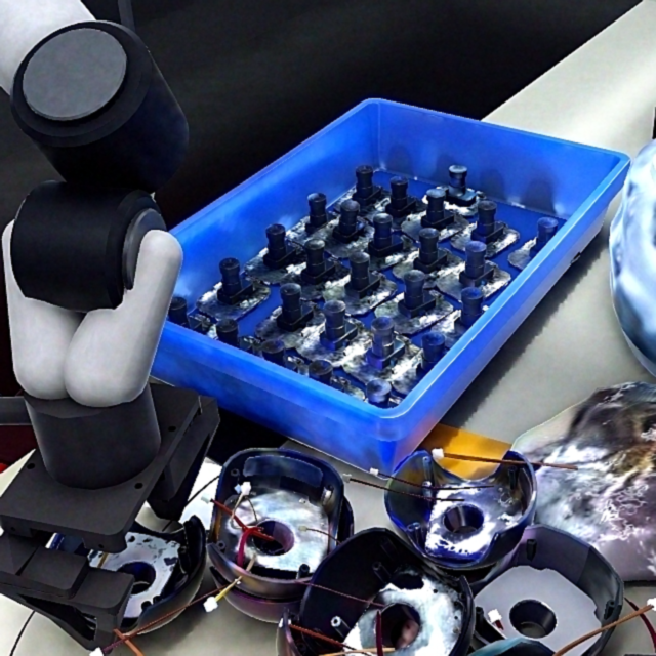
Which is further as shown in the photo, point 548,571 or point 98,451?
point 548,571

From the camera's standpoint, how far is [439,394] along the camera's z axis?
1.899ft

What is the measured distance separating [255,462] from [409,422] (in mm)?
93

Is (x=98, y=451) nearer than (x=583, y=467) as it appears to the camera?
Yes

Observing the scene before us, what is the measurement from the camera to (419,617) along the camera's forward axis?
1.532ft

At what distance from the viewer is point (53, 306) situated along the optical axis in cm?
42.6

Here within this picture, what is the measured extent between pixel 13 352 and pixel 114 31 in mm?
149

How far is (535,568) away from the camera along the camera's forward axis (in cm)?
52.1

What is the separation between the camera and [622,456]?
0.58m

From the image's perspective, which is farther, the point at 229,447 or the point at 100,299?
the point at 229,447

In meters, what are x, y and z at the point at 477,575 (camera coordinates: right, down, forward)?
(0.085, 0.141, 0.541)

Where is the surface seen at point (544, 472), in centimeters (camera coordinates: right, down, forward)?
(13.0, 8.7, 57.3)

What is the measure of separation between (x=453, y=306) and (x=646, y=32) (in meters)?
0.66

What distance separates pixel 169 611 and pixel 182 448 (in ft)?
0.28

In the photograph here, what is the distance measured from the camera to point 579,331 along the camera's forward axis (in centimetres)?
71.8

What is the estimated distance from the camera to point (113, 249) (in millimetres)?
402

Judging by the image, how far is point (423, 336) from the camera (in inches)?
25.70
